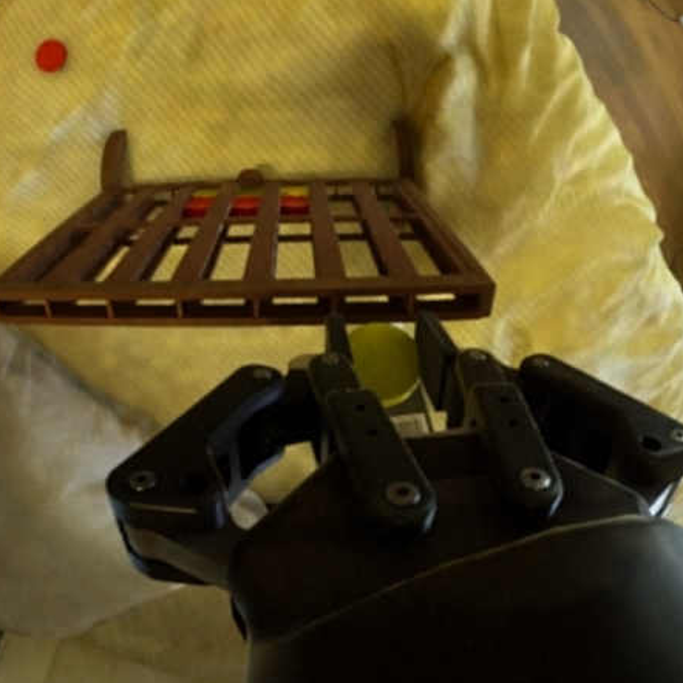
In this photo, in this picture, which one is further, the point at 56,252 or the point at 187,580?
the point at 56,252

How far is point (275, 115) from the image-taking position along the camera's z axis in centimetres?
37.3

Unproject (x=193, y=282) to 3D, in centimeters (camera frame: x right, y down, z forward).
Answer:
(-6.6, -2.6, 19.9)

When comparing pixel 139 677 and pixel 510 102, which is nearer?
pixel 510 102

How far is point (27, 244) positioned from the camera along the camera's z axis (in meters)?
0.399

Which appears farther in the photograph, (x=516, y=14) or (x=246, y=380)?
(x=516, y=14)

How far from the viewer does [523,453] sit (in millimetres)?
85

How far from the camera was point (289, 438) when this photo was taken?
12.5cm

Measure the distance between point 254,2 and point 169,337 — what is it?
0.348m

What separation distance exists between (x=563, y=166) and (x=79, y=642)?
1.611 m

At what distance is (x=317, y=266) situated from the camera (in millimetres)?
219

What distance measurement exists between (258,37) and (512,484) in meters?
0.381

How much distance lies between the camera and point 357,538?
0.244 feet

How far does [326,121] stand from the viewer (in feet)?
1.250

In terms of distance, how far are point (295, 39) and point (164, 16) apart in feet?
0.384

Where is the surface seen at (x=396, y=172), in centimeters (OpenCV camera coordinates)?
(5.0, -14.4, 37.8)

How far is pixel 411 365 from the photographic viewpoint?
169mm

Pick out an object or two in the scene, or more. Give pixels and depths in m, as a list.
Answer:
- brown game rack (59, 271): 0.207 m
